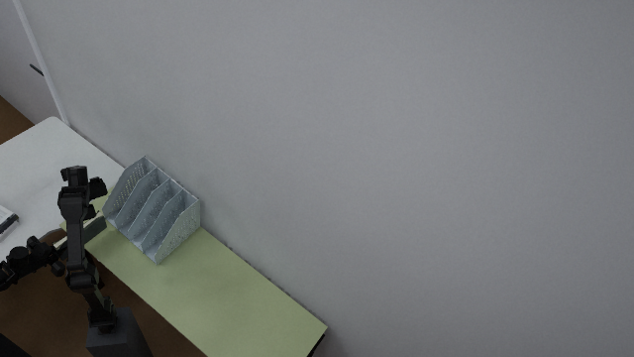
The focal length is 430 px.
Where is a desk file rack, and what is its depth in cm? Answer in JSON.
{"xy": [163, 218], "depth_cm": 183.8}
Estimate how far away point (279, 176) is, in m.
1.365
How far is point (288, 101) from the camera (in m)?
1.120
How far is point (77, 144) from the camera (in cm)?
217.5
